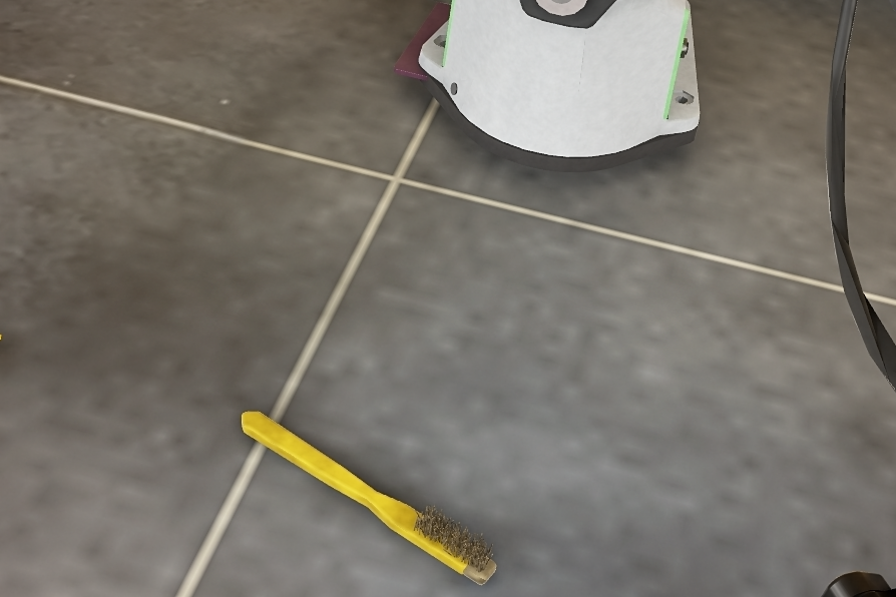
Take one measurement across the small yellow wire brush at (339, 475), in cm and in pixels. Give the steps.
Physical size ≈ 15.0 cm
Edge pixels: (241, 418), (496, 567)
Size in the image = √((496 − 241)² + (567 − 418)²) = 295 px
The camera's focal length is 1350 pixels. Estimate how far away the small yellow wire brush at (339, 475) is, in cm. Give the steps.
Depth = focal length × physical size ÷ size in the image = 1350 × 15.0 ÷ 295 = 68.6 cm
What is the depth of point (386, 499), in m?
0.647
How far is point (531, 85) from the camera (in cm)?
81.2
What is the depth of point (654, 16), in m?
0.800
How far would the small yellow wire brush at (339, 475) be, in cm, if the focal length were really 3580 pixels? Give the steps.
Depth = focal length × physical size ÷ size in the image = 3580 × 15.0 ÷ 295 = 182.0 cm
